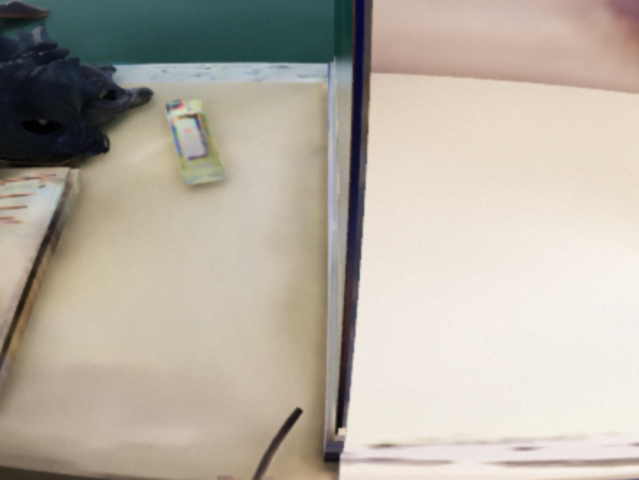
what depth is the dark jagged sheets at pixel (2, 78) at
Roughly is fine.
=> 15 inches
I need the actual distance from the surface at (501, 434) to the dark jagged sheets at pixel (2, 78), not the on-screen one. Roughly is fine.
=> 13 inches
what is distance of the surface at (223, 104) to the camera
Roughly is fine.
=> 19 inches
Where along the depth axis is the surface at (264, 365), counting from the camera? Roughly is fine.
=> 12 inches
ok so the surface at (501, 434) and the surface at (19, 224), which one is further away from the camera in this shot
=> the surface at (19, 224)
